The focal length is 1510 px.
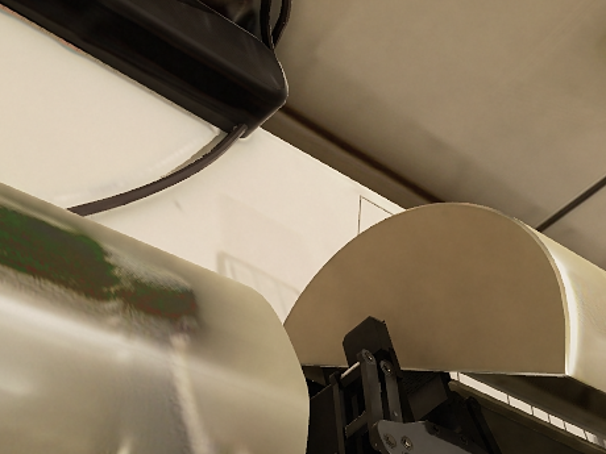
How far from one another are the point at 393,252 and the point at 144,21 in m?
0.233

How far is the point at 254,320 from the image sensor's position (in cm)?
55.1

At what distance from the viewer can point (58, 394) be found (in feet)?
1.513

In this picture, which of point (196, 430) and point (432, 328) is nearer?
point (196, 430)

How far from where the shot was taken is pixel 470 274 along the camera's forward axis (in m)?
0.610

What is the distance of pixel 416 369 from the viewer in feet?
2.014

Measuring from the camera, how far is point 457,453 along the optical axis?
22.36 inches

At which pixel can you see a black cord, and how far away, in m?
[187,173], 0.789 m

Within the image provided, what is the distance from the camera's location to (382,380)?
1.872ft

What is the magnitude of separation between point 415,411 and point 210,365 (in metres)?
0.129

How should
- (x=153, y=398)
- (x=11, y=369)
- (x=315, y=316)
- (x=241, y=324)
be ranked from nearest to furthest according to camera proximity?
1. (x=11, y=369)
2. (x=153, y=398)
3. (x=241, y=324)
4. (x=315, y=316)

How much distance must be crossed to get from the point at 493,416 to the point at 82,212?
0.694 ft

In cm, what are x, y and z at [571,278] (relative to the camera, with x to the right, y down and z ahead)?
(10.4, 2.0, 58.4)

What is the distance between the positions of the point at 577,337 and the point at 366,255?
0.120 m

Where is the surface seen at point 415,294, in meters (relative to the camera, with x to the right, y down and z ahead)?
(0.047, 0.028, 0.628)

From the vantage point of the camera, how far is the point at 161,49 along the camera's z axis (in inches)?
32.22

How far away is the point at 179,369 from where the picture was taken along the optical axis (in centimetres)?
49.8

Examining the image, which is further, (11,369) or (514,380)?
(514,380)
